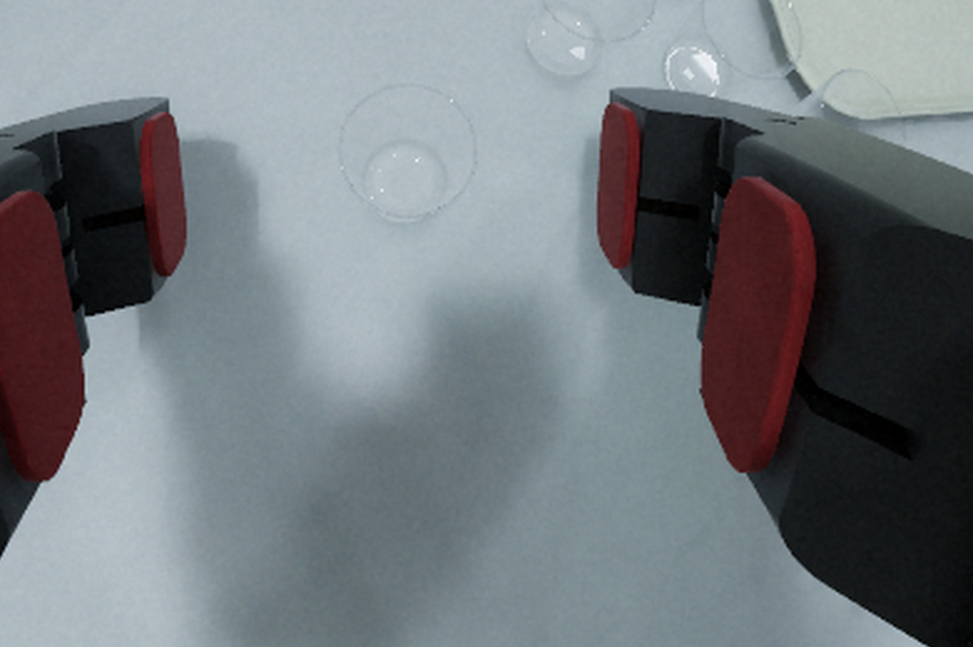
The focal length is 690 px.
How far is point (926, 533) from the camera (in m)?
0.050
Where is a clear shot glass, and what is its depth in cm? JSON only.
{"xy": [404, 150], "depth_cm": 19.9}
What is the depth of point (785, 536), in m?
0.065
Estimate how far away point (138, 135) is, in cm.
13.0
